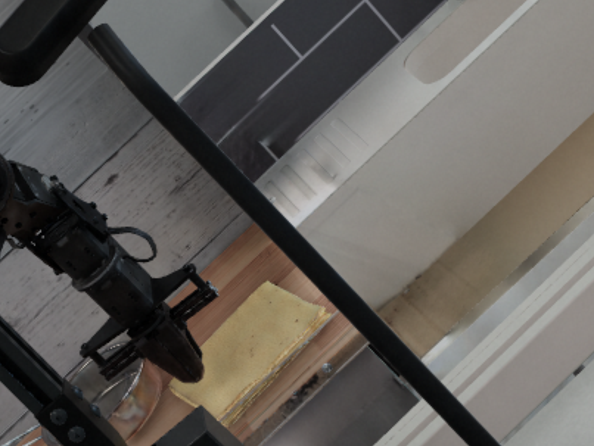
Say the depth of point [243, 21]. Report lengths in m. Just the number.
2.14
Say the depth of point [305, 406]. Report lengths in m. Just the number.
1.44
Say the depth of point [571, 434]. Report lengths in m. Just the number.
1.26
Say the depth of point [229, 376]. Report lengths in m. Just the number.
1.47
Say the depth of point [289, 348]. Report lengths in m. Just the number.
1.44
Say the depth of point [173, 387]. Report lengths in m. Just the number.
1.51
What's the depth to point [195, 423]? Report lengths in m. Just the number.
1.17
